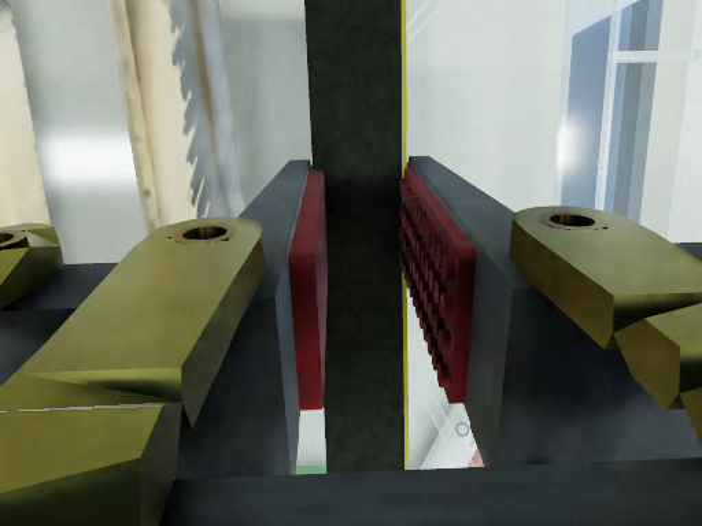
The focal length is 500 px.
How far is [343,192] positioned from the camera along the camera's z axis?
10.2 centimetres

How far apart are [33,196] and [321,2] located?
132 mm

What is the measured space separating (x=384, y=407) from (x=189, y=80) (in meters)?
0.086

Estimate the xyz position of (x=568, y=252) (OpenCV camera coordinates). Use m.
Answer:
(0.017, -0.001, 0.040)

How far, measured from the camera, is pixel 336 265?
0.348 ft

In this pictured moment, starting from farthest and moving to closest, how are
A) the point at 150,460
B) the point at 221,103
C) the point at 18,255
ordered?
1. the point at 221,103
2. the point at 18,255
3. the point at 150,460

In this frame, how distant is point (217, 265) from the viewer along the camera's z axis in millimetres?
39

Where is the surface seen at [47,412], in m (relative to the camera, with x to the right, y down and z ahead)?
(-0.014, 0.007, 0.023)

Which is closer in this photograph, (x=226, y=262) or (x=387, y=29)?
(x=226, y=262)

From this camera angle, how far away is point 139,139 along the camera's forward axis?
80 millimetres

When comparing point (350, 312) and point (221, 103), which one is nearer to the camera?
point (350, 312)

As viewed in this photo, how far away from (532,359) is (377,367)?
0.066m

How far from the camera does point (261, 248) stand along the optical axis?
0.046 meters

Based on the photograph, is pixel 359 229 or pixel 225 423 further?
pixel 359 229

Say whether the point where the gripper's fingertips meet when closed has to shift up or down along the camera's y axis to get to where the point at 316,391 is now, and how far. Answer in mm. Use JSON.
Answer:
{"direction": "down", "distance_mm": 27}

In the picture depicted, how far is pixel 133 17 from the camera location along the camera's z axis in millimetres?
79

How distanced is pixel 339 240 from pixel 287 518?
8.4 cm

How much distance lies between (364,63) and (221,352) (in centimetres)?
7.7

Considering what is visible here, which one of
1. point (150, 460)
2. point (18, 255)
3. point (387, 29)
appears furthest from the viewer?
point (387, 29)

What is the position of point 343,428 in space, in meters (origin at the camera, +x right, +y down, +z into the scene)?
(-0.002, 0.037, 0.113)

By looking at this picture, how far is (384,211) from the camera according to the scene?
0.103 meters

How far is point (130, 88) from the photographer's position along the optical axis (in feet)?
0.257

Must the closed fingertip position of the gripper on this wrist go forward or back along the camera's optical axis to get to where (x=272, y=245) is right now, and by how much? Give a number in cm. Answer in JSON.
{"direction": "back", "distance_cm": 5.3}

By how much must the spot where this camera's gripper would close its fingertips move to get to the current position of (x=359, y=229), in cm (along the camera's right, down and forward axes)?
(0.0, 0.4, -0.5)

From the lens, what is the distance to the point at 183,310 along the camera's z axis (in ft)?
0.104

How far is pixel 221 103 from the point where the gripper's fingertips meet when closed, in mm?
73

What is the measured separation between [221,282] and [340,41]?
73 millimetres
